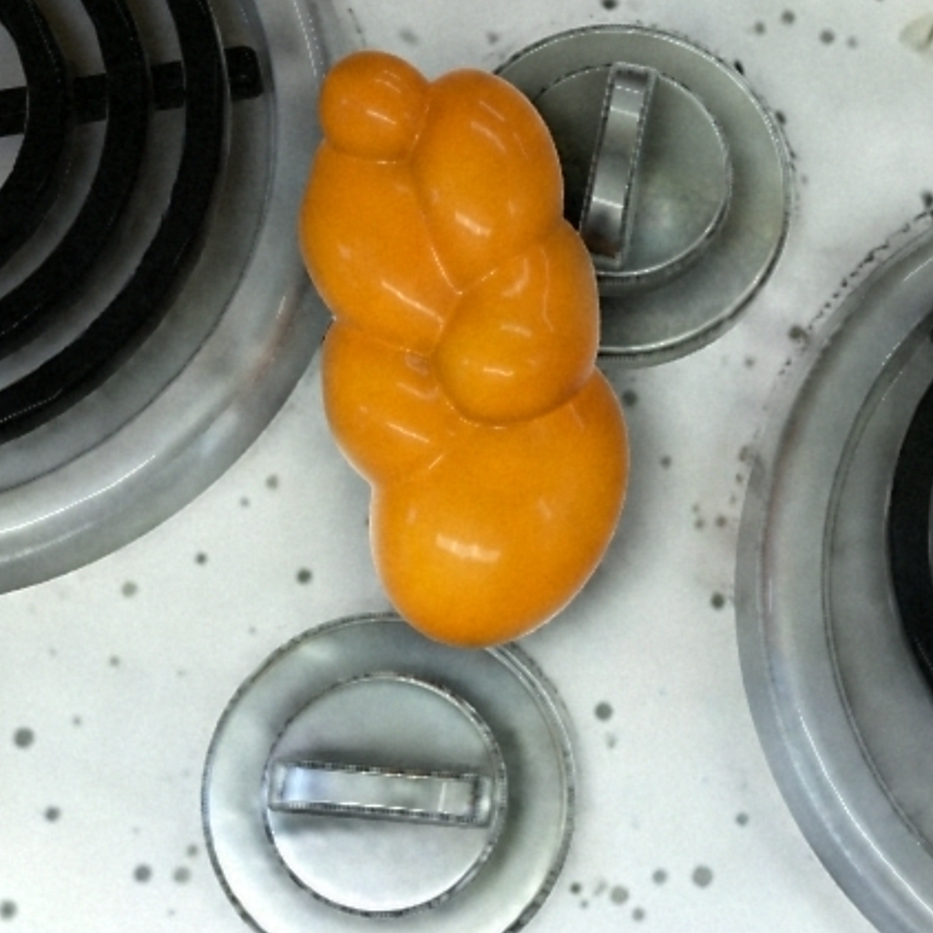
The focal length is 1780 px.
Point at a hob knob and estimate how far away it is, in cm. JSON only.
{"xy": [348, 797], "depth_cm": 23.4}
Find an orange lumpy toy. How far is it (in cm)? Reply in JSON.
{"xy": [430, 292], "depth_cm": 23.8}
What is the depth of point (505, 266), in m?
0.237
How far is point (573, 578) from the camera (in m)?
0.243
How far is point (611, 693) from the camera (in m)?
0.258
